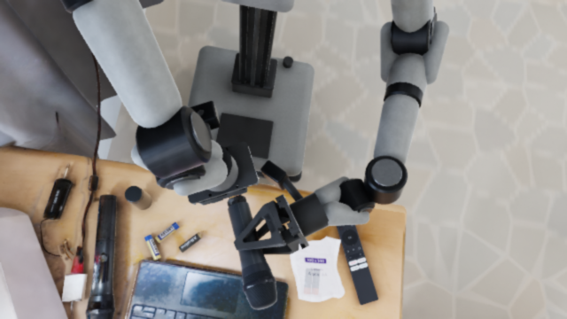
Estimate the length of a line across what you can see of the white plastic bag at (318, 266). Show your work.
True span ~ 12.0 cm
Endpoints: (313, 240), (325, 300)
Span in pixels = sqrt((325 - 313)**2 + (300 - 240)**2) = 61 px
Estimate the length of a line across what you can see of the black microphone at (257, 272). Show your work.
True span ~ 8.7 cm
Endpoints: (255, 249), (262, 309)
Span in pixels = sqrt((262 - 255)**2 + (309 - 249)**2) = 60 px
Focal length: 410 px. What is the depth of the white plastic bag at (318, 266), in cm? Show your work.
Distance = focal length * true span / span in pixels = 410 * 12.0 / 61 = 80.7 cm
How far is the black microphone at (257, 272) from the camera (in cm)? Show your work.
Distance = focal length * true span / span in pixels = 410 * 8.7 / 60 = 59.4 cm
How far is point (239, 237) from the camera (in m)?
0.627
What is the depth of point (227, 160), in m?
0.540
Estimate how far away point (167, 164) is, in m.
0.411
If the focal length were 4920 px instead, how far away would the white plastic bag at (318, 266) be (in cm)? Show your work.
Distance = focal length * true span / span in pixels = 4920 * 12.0 / 61 = 967.9 cm
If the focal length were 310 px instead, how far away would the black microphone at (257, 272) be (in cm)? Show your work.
Distance = focal length * true span / span in pixels = 310 * 8.7 / 60 = 45.0 cm
